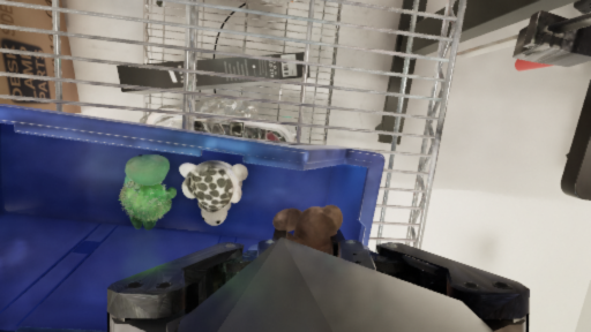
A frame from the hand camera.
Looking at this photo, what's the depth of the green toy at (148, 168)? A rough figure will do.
26 cm
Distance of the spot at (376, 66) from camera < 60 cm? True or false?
false
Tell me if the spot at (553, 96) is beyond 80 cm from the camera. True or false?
true
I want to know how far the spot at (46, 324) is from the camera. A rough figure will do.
18 cm
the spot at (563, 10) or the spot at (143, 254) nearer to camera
the spot at (143, 254)
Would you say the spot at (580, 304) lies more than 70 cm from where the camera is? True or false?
true
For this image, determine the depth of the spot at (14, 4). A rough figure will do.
25 cm
